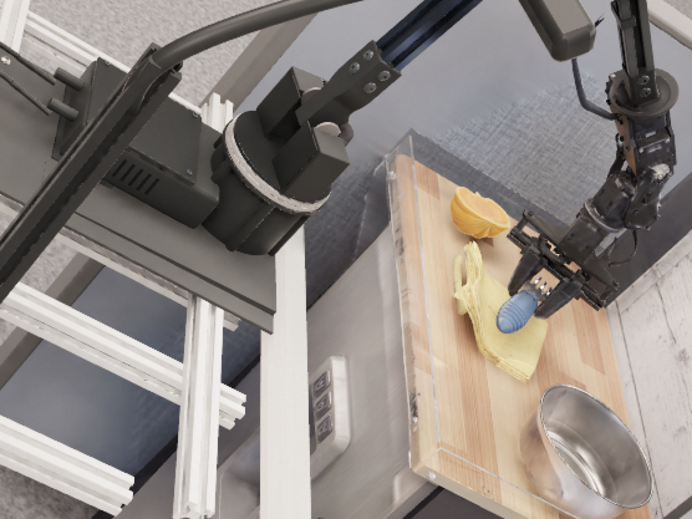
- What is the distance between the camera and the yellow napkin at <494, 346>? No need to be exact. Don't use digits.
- five feet
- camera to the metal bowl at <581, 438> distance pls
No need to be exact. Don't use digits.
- five feet
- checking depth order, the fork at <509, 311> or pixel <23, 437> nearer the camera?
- pixel <23, 437>
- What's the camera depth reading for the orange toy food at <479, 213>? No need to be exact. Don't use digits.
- five feet
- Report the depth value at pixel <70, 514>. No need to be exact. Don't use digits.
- six feet
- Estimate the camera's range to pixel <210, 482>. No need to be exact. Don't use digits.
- four feet
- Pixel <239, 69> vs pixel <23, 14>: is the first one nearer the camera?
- no
